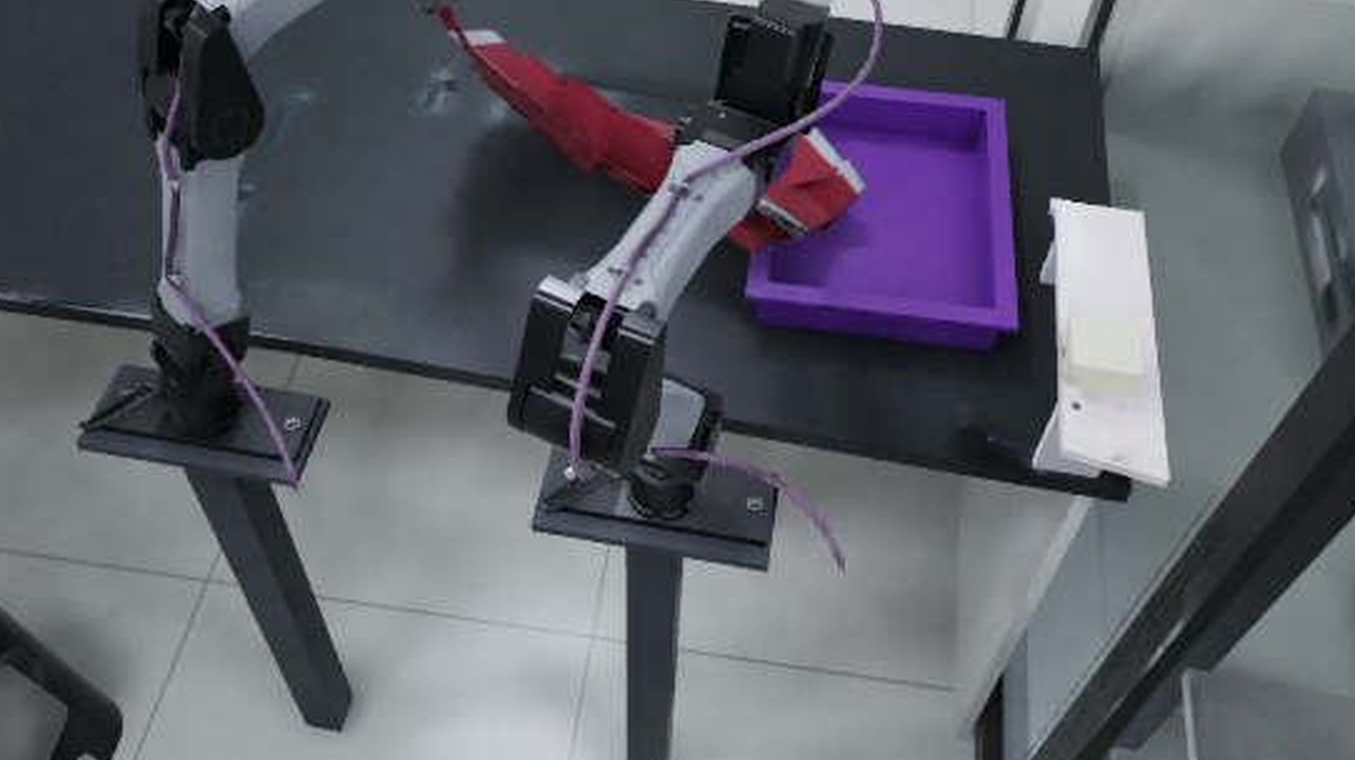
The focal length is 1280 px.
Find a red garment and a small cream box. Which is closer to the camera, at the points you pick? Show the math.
Red garment: pixel (541, 98), depth: about 146.7 cm
Small cream box: pixel (1091, 356), depth: about 118.3 cm
Comparison: 118.3 < 146.7
Closer to the camera: small cream box
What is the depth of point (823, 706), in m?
1.85
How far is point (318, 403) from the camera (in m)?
1.28
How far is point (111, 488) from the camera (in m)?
2.07
